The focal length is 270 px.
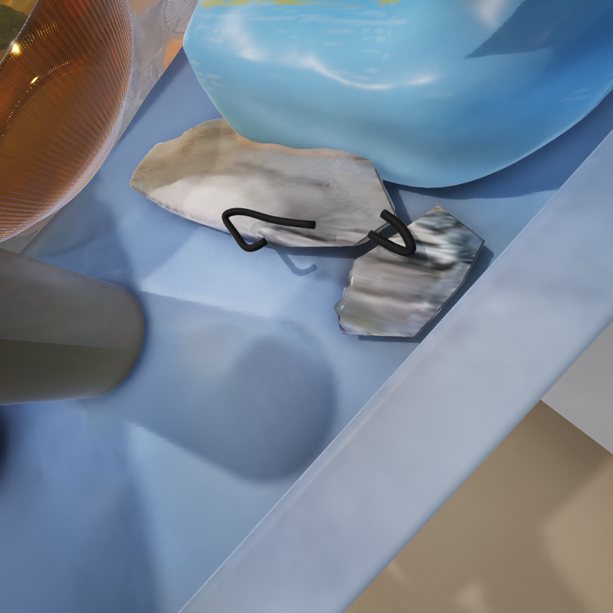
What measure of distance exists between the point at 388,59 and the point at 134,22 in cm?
27.0

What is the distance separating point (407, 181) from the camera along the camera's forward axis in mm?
125

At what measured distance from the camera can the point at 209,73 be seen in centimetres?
12.4

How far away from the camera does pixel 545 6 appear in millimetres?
69

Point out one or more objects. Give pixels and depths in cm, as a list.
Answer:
- flat angular slab (407, 300): 11.2 cm

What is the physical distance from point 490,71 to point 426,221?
0.049 metres

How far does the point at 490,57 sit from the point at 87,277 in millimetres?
192

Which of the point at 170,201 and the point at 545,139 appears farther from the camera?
the point at 170,201

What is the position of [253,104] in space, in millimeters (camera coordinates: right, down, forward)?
(-23, -92, 127)

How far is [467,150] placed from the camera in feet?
0.334

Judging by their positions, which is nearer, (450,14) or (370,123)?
(450,14)

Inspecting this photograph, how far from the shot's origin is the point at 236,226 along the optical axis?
0.475 ft

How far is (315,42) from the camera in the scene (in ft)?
0.336

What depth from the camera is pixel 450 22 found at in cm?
8.2

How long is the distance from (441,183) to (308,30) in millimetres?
77

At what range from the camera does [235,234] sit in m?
0.125

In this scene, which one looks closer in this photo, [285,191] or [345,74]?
[345,74]

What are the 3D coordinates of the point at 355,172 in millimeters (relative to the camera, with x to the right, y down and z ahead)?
(23, -61, 125)
